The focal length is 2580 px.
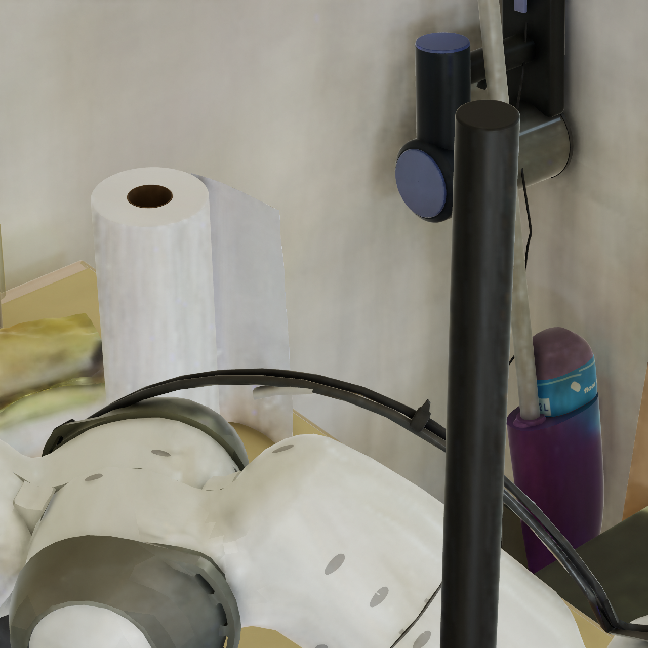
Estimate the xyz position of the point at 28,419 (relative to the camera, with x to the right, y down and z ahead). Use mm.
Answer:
(-279, 90, 2435)

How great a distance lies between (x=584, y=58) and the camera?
118.13 inches

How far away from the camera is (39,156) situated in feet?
8.832

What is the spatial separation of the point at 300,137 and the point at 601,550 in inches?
22.76

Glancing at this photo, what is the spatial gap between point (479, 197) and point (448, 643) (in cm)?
24.4

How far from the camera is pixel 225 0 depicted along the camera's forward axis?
9.083 ft

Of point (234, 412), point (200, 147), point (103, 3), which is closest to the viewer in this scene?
point (234, 412)

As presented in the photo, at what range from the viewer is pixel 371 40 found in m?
2.943

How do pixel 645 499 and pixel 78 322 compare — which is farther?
pixel 645 499

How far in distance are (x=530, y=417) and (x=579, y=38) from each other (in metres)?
0.460

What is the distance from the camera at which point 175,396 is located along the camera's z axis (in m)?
2.365

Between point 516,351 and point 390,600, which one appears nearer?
point 390,600

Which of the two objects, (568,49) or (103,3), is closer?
(103,3)

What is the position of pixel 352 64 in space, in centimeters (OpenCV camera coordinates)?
(3.2, -29.6, 293.9)

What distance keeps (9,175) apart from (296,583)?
1.379 metres

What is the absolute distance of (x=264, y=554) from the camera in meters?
1.365

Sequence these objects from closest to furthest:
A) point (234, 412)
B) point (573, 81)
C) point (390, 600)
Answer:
1. point (390, 600)
2. point (234, 412)
3. point (573, 81)

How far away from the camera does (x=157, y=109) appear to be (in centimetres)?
277.2

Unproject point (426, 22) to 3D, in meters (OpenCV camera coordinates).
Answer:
(0.118, -0.350, 2.989)

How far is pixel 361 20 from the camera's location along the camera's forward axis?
291.8 cm

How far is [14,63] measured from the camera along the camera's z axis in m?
2.617

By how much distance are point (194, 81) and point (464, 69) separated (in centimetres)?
32.6
